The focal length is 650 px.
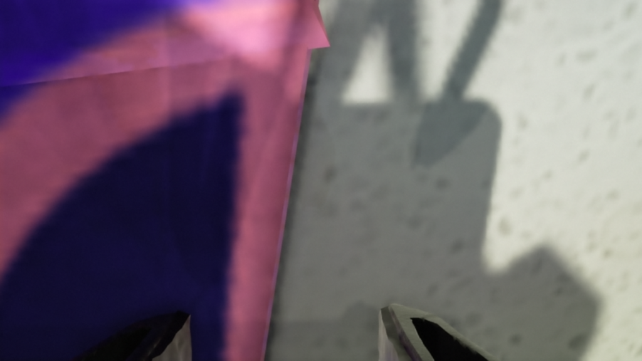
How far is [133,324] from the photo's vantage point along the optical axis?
0.309 feet

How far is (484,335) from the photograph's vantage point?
14.6 cm

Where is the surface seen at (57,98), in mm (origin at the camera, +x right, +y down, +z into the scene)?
(-37, -11, 90)

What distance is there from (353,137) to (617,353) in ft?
0.30

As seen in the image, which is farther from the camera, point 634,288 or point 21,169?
point 634,288

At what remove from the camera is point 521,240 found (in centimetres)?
13.7

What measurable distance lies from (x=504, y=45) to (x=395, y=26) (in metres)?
0.02

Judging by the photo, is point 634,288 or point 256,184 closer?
point 256,184

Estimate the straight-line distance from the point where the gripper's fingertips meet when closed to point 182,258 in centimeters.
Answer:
2.0

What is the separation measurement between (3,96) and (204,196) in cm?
3.2

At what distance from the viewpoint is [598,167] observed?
0.13 meters

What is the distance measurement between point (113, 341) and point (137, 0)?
0.148 feet

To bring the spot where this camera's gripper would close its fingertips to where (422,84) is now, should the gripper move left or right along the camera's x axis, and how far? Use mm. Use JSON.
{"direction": "right", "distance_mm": 24}

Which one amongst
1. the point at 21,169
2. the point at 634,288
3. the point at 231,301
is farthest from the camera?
the point at 634,288

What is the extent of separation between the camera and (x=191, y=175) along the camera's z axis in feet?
0.33

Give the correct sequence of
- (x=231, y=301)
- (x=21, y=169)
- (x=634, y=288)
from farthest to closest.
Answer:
(x=634, y=288) → (x=231, y=301) → (x=21, y=169)

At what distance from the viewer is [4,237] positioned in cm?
9.9

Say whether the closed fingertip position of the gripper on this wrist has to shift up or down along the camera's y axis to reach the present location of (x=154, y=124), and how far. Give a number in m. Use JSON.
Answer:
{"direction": "up", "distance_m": 0.031}

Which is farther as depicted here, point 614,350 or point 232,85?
point 614,350

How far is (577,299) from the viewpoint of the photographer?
0.15 metres

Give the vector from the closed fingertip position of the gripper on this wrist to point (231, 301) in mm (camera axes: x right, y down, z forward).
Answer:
(-10, -1, 12)

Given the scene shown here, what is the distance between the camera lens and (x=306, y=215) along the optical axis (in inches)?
4.86

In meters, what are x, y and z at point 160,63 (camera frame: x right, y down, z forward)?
(-0.022, -0.016, 0.090)

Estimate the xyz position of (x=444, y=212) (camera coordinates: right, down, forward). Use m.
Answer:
(0.025, 0.006, 0.130)

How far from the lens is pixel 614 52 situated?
0.12 meters

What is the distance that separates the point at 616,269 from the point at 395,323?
0.250 ft

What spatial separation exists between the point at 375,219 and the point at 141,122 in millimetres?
52
